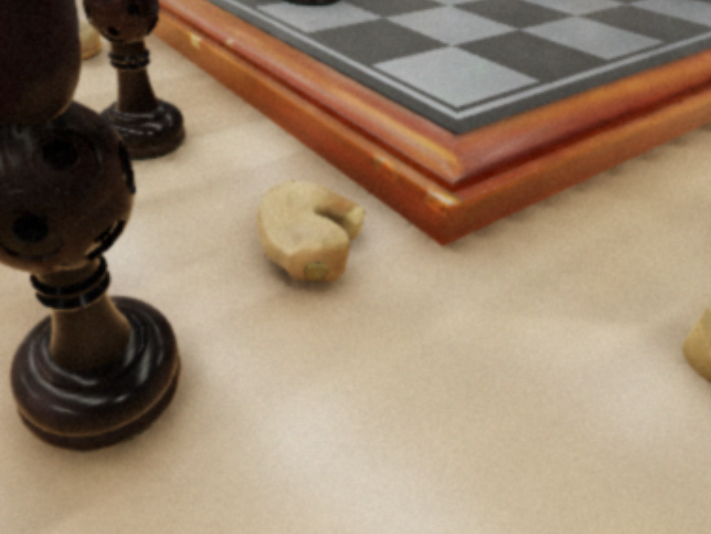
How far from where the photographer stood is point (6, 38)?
5.8 centimetres

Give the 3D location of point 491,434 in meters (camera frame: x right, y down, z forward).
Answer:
(0.024, 0.030, 0.108)

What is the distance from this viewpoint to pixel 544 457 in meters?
0.106

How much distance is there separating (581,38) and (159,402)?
214mm

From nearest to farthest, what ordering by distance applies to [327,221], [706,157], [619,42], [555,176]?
[327,221], [555,176], [706,157], [619,42]

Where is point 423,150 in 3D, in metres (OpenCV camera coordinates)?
(0.018, -0.032, 0.153)

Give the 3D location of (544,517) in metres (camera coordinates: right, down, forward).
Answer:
(0.030, 0.040, 0.098)

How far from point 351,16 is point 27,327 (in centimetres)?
18.2

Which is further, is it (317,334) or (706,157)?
(706,157)

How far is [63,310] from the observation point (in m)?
0.085

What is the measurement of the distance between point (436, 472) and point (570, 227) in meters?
0.089

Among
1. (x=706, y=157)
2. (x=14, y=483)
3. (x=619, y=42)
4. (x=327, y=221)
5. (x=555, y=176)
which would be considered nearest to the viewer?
(x=14, y=483)

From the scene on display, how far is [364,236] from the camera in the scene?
15.0 cm

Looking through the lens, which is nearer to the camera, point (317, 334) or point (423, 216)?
point (317, 334)

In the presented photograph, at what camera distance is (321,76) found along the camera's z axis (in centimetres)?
18.4

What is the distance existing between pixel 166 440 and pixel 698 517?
89 millimetres

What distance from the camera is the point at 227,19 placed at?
0.729ft

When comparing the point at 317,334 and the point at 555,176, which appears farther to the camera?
the point at 555,176

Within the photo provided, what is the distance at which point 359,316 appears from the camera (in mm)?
128

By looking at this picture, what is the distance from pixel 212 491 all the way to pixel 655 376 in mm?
91

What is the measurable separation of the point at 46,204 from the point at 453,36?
192 mm

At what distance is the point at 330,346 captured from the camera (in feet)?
0.394

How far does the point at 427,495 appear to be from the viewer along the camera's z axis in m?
0.098
